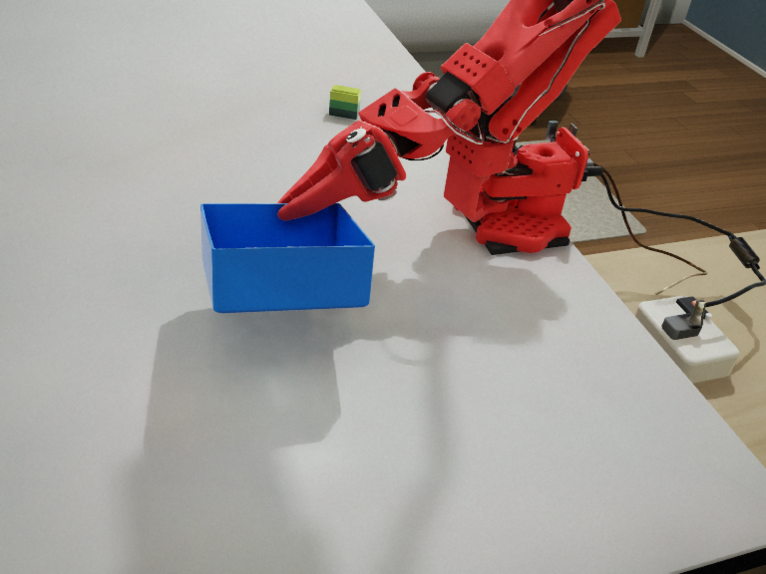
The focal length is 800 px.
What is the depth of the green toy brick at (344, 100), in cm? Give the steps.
True size ≈ 3.4 cm
Opposite edges: (342, 117), (347, 86)
Apparent size = √((347 − 342)² + (117 − 86)²) = 31 px
Distance from the camera = focal length × true size ÷ apparent size = 800 × 3.4 ÷ 31 = 87.7 cm
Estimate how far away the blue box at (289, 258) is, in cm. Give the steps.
True size ≈ 11.6 cm
Opposite edges: (202, 258), (374, 258)
Apparent size = 374 − 202 = 172 px
Distance from the camera = focal length × true size ÷ apparent size = 800 × 11.6 ÷ 172 = 54.0 cm
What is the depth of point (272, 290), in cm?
52.3
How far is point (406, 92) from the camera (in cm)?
64.6
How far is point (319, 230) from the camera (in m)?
0.63
